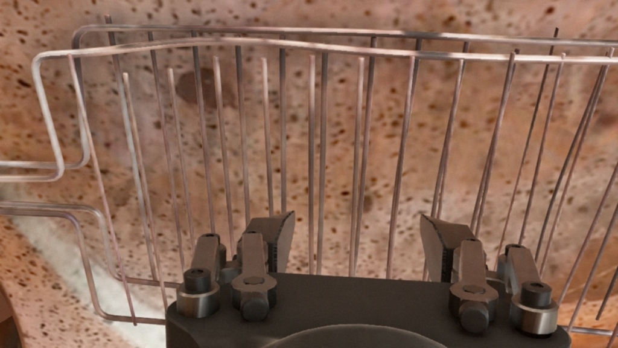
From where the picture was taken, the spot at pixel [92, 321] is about 362 mm away.
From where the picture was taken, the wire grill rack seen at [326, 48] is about 225 mm away.
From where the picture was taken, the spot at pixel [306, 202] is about 327 mm away.
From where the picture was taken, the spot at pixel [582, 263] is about 349 mm away.
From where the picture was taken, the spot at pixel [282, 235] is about 198 mm away.
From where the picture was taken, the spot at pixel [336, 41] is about 259 mm away.
